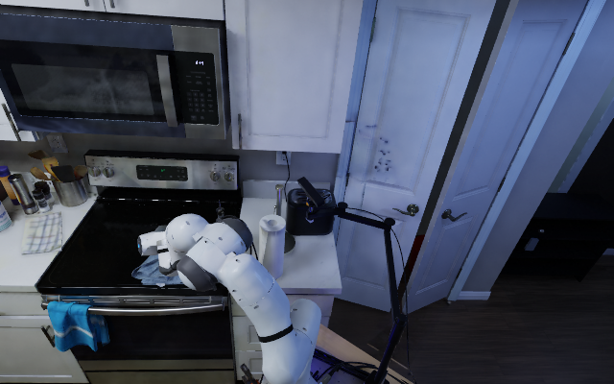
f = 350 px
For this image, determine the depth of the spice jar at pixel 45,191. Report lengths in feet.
5.7
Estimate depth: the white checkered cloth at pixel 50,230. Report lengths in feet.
5.4
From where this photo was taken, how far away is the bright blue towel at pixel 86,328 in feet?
4.8
